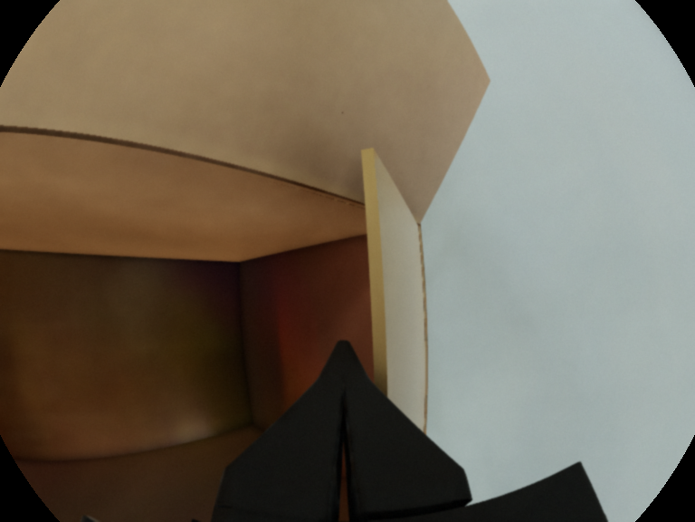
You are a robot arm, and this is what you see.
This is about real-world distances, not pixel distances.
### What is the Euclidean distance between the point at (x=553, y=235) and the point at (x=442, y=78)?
278 millimeters

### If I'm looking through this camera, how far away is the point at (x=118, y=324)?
268 millimeters

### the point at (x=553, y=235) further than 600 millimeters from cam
No

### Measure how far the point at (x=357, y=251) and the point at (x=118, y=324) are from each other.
344 millimeters

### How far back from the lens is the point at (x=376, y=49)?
105 millimeters

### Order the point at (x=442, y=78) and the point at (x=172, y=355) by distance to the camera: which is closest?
The point at (x=442, y=78)

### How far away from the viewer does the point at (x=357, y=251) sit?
266 millimeters

